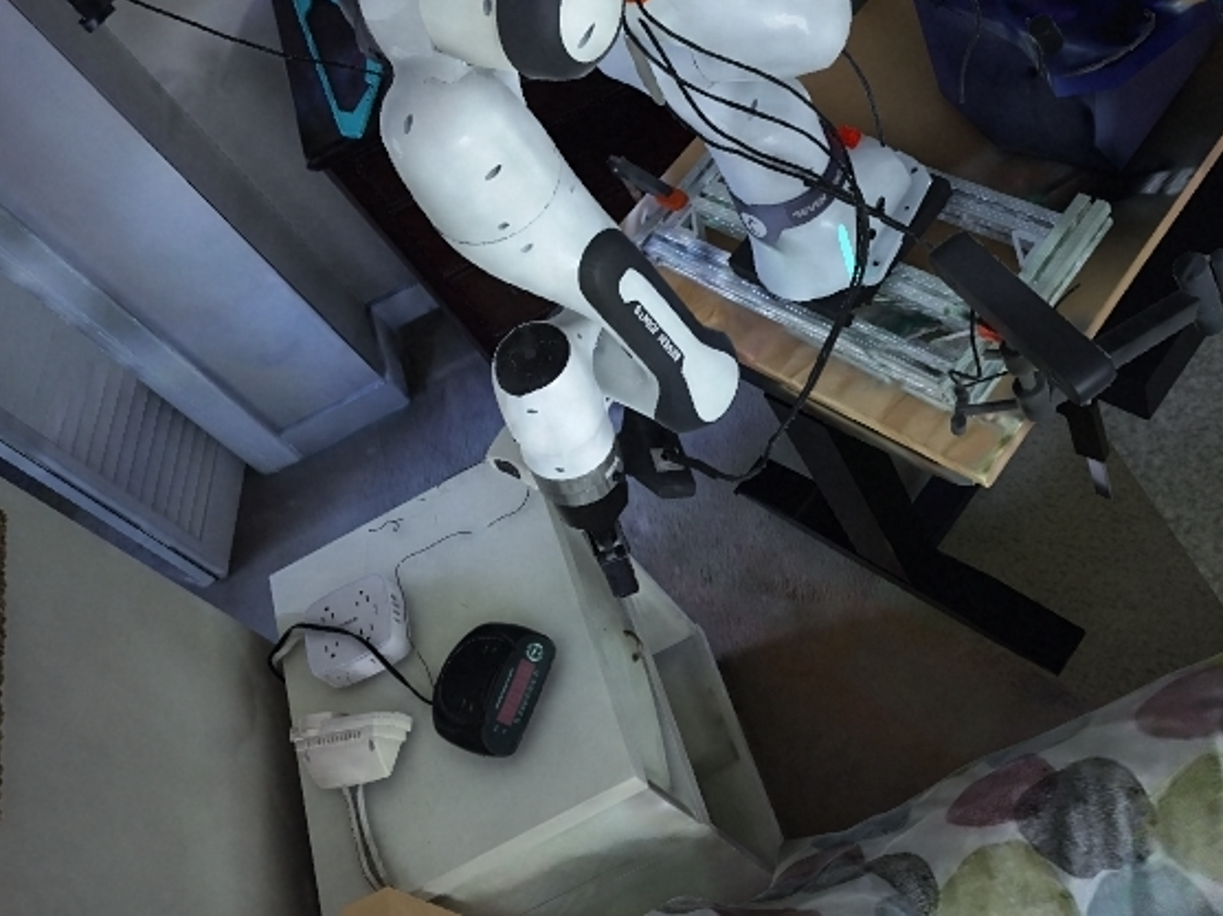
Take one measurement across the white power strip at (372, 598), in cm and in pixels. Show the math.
True span ≈ 7.1 cm
Endpoints: (355, 634), (384, 576)
Span in pixels = √((384 - 355)² + (634 - 576)²) = 65 px
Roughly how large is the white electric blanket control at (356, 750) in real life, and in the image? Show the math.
True span ≈ 10.7 cm
Endpoints: (296, 750), (399, 750)
Span in pixels = 399 - 296 = 103 px
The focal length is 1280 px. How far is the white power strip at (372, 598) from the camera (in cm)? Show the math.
Distance = focal length · true span / span in pixels = 1280 · 7.1 / 65 = 139.8 cm
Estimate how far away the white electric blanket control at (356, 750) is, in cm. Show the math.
Distance = focal length · true span / span in pixels = 1280 · 10.7 / 103 = 133.0 cm
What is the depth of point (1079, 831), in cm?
136.4
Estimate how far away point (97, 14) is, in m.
1.275
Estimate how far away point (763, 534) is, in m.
2.177
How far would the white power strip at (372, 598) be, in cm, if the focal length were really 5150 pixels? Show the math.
Distance = focal length · true span / span in pixels = 5150 · 7.1 / 65 = 562.5 cm
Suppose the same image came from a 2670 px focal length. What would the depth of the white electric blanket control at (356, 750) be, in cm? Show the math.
Distance = focal length · true span / span in pixels = 2670 · 10.7 / 103 = 277.4 cm
